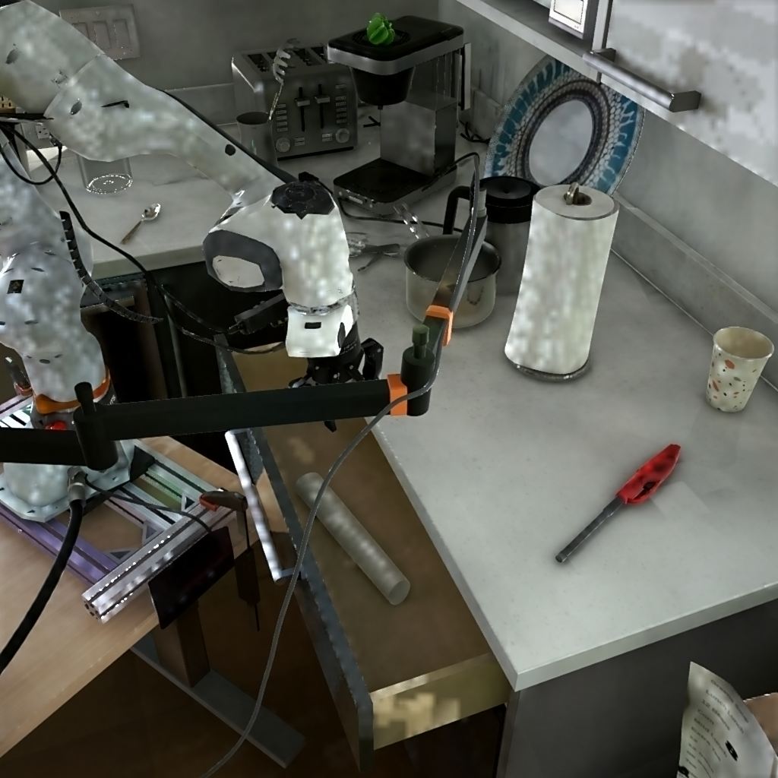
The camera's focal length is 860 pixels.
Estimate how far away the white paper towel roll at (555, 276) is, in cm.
131.2
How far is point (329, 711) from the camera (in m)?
1.93
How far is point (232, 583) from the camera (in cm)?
221.5
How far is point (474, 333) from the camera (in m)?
1.50
